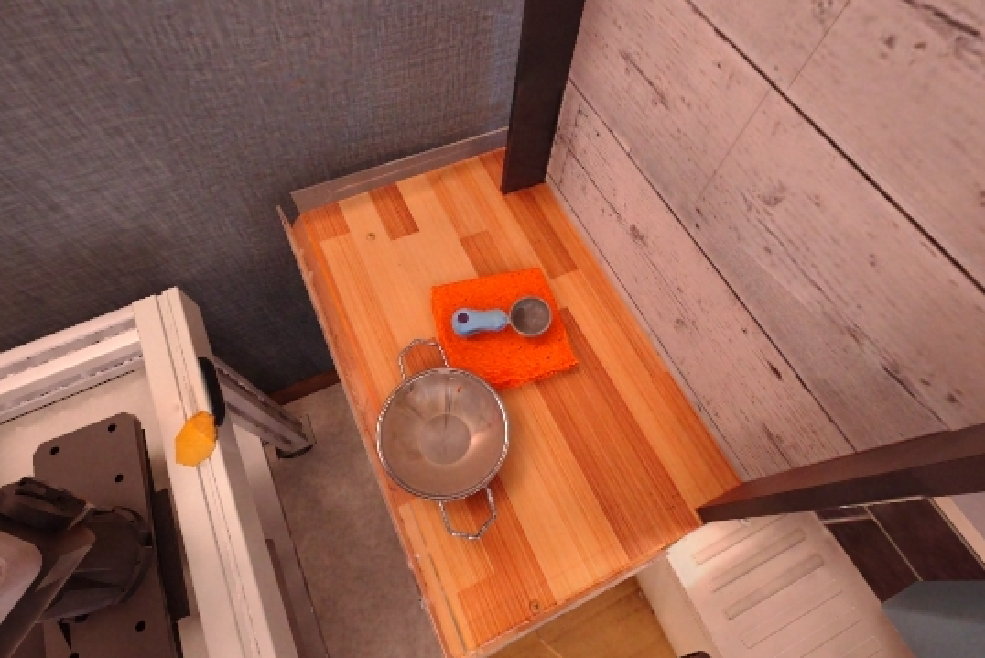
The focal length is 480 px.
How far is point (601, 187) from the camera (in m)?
0.39
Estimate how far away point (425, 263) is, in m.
0.44
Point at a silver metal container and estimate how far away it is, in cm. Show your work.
Position in the image: (436, 444)
Endpoints: (401, 487), (492, 388)
Size in the image = sqrt((492 - 401)^2 + (487 - 388)^2) = 134 px
True size ≈ 9.6 cm
Distance = focal length * true size / size in the image = 480 * 9.6 / 134 = 34.4 cm
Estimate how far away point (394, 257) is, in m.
0.44
